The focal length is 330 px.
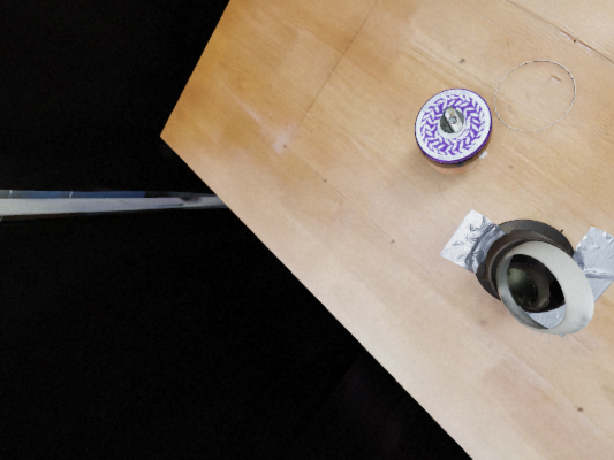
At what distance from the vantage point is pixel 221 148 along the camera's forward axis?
57.0 centimetres

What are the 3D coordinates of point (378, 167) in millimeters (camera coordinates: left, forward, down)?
(-101, 453, -88)

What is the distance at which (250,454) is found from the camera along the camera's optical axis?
0.574m

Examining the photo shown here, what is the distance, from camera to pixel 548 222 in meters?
0.371

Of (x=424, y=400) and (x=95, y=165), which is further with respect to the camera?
(x=95, y=165)

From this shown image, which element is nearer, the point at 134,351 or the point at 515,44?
the point at 515,44

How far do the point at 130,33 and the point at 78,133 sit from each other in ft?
0.614

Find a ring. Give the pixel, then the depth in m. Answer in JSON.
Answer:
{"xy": [518, 285], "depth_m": 0.325}

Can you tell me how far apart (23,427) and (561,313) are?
65.3 centimetres

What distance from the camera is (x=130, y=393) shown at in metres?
0.505

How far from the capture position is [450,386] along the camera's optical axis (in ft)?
1.429

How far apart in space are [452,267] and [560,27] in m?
0.297

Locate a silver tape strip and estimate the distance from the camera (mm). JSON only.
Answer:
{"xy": [477, 231], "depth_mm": 404}

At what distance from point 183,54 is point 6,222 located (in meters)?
0.417

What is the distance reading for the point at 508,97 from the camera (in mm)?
378

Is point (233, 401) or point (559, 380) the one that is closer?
point (559, 380)

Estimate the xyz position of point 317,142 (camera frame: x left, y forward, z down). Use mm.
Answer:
(-17, 490, -132)

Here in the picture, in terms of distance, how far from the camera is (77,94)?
1.748ft

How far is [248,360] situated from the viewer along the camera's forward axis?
0.695 metres
